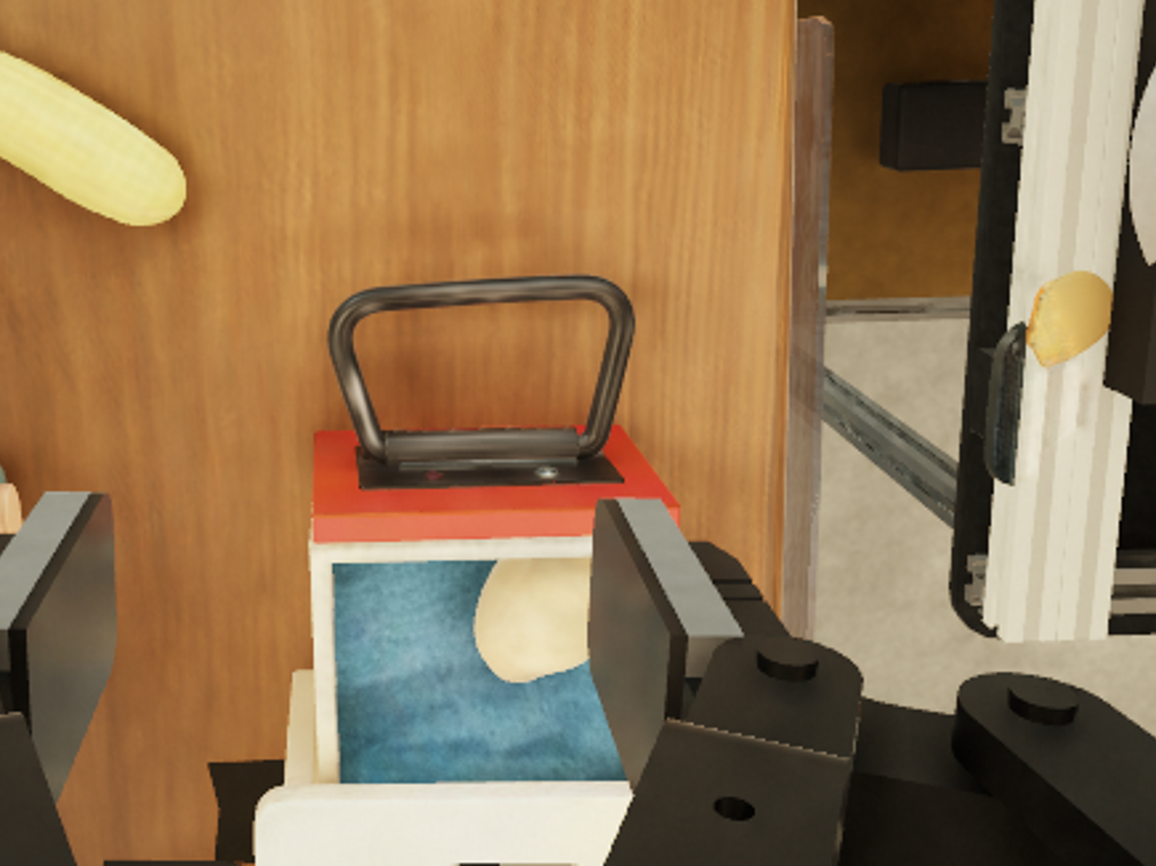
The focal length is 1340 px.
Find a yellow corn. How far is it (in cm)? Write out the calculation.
Location: (78, 150)
Opposite edges: (29, 174), (79, 93)
Span in the image = √((79 − 29)² + (174 − 93)²) = 95 px
True span ≈ 3.1 cm
Distance from the camera = focal length × true span ÷ span in the image = 1340 × 3.1 ÷ 95 = 43.7 cm
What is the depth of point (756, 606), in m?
0.13
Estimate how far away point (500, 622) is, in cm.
42.3
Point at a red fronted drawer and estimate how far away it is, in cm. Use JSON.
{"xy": [567, 466], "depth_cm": 43.5}
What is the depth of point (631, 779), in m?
0.13
